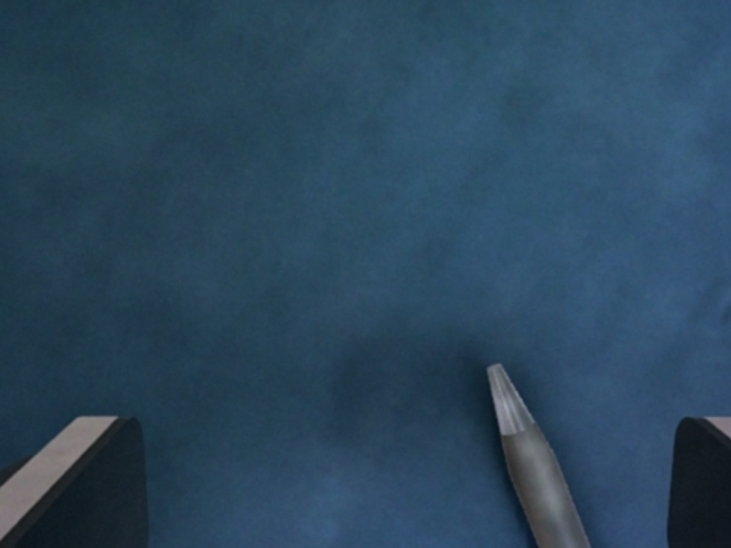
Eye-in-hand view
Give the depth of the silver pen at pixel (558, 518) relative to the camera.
approximately 5.3 in
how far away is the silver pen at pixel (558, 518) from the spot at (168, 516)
approximately 3.1 in
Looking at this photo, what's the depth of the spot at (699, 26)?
approximately 5.5 in
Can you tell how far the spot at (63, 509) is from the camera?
approximately 2.7 in
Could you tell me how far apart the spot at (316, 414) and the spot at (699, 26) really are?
approximately 4.4 in
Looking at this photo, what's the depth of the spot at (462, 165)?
approximately 5.6 in
